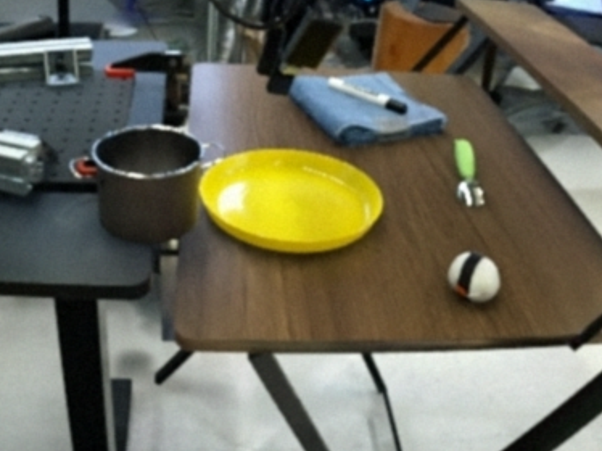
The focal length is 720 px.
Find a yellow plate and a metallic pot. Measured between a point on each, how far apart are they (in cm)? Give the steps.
Yellow plate: pixel (309, 192), depth ≈ 75.1 cm
Metallic pot: pixel (153, 177), depth ≈ 57.7 cm
Offset in the image plane ≈ 15.2 cm
Depth offset = 75.1 - 57.7 = 17.4 cm
Distance = √(offset in the image plane² + depth offset²) = √(15.2² + 17.4²) = 23.1 cm
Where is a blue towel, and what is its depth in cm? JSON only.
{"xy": [322, 103], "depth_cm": 91.5}
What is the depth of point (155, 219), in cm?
59.9
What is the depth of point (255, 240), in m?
0.655
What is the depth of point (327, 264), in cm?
64.6
